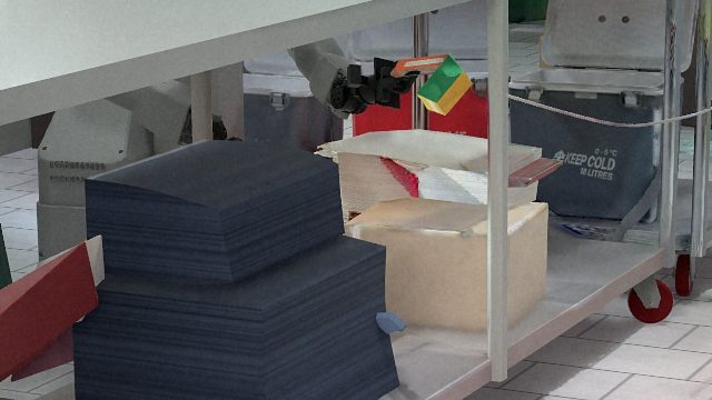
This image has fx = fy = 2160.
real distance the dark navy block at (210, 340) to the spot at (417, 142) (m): 1.32
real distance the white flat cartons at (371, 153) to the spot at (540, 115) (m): 0.61
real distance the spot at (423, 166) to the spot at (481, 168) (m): 0.12
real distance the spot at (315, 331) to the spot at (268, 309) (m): 0.18
